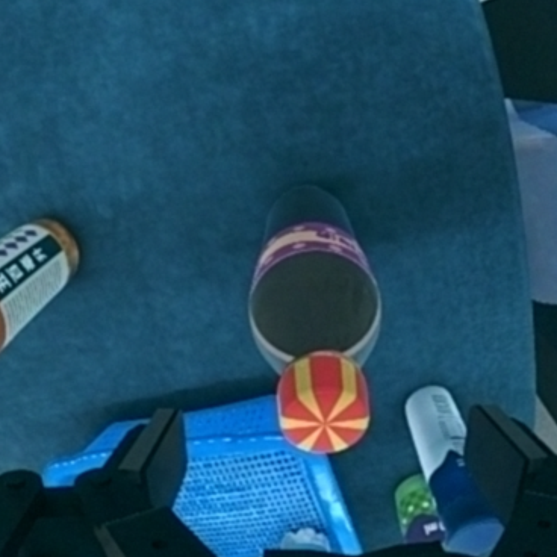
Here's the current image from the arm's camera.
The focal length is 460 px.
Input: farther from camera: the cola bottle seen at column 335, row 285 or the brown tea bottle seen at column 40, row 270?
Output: The brown tea bottle.
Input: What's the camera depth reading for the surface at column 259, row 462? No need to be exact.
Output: 47cm.
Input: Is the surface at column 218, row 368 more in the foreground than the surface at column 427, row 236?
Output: No.
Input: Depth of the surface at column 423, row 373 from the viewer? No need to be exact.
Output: 42cm.
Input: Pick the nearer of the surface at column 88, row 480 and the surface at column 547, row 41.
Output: The surface at column 88, row 480.
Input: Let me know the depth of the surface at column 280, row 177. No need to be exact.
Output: 35cm.
